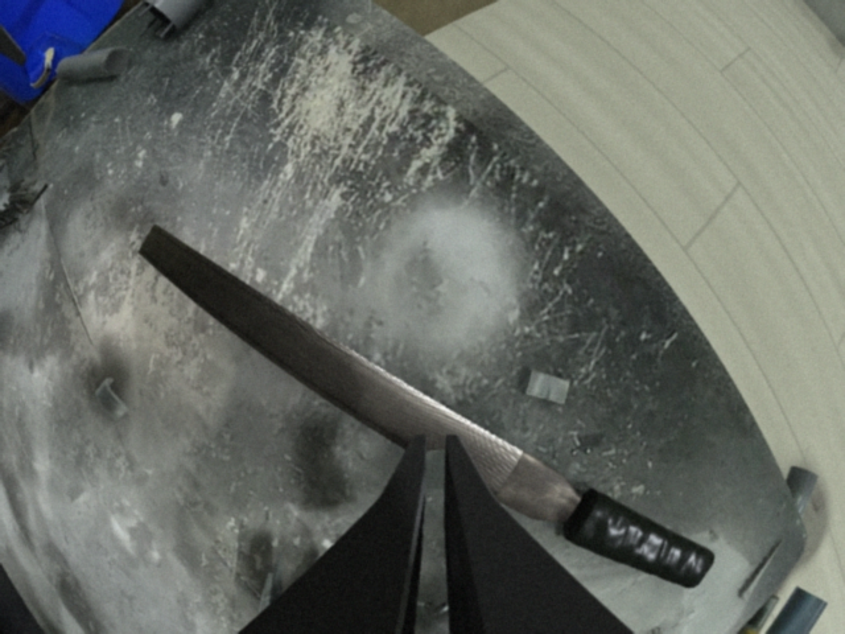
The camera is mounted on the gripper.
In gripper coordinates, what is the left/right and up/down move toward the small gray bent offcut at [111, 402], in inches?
left by 6.2, then down by 1.0
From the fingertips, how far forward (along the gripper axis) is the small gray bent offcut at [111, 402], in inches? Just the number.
1.4
